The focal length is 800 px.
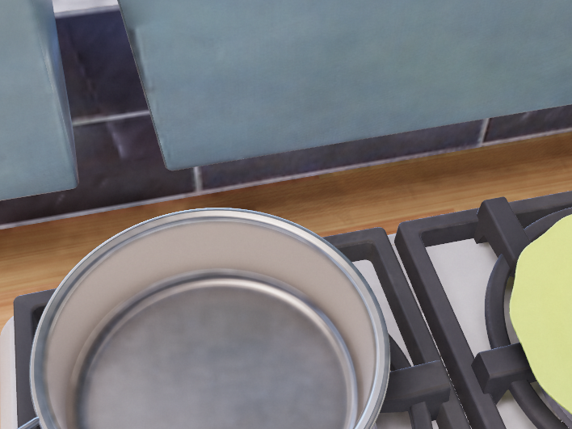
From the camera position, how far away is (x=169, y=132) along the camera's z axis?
0.263m

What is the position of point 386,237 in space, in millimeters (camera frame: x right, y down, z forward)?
(37, 8, 294)

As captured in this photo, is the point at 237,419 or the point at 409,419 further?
the point at 409,419

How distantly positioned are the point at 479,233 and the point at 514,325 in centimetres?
6.1

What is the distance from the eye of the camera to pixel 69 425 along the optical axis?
0.755 ft

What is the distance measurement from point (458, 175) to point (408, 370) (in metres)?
0.123

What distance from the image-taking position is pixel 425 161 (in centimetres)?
35.1

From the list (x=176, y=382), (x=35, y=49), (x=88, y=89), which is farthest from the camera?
(x=88, y=89)

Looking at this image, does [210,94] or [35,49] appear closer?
[35,49]

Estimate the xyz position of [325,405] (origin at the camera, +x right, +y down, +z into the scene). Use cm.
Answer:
(1.2, 5.7, 23.9)

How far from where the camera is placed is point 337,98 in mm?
270

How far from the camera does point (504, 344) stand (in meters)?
0.261

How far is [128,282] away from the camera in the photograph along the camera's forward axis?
10.01 inches

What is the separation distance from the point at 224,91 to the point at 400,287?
91mm

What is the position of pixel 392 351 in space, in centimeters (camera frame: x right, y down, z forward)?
(3.4, 4.4, 25.8)

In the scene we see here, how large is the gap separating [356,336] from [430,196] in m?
0.112

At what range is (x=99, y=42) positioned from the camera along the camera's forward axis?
10.56 inches

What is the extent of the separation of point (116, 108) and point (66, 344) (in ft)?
0.312

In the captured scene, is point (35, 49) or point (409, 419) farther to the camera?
point (409, 419)

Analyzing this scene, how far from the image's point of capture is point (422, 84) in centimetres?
27.5

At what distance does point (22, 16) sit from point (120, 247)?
0.237ft

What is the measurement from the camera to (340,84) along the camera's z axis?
264 mm

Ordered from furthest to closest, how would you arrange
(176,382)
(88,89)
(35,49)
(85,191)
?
(85,191), (88,89), (176,382), (35,49)
